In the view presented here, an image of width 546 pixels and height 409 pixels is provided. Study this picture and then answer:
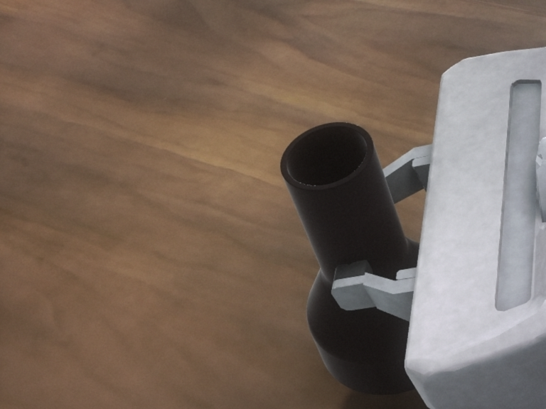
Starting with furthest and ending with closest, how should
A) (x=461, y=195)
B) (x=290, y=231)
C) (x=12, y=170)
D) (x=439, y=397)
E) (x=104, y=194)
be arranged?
(x=12, y=170) > (x=104, y=194) > (x=290, y=231) > (x=461, y=195) > (x=439, y=397)

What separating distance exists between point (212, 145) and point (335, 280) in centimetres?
31.0

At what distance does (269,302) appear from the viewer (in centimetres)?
75.8

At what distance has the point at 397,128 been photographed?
832 mm

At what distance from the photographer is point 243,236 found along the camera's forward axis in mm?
807

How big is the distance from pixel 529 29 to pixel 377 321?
1.073 ft

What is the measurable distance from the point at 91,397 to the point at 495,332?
1.038 feet

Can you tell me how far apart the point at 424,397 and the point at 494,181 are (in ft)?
0.35

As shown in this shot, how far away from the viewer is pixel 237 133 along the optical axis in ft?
2.90

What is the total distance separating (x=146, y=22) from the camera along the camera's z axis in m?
1.03

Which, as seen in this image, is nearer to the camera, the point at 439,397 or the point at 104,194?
the point at 439,397

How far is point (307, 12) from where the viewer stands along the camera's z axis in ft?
3.15

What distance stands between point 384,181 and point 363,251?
34 mm

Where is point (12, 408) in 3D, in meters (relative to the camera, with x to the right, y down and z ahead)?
(-0.158, 0.124, 0.766)

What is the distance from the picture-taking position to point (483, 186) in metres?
0.58

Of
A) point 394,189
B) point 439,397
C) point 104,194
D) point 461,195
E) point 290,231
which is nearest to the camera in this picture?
point 439,397

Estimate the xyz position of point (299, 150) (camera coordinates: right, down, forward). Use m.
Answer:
(0.012, -0.025, 0.592)

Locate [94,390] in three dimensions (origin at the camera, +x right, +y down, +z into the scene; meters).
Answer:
(-0.106, 0.111, 0.754)

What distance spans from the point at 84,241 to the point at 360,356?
0.963ft

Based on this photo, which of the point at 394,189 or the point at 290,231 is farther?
the point at 290,231

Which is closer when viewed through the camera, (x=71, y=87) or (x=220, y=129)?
(x=220, y=129)

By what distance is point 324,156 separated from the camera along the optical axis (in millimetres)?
602

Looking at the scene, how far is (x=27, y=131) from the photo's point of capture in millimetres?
972
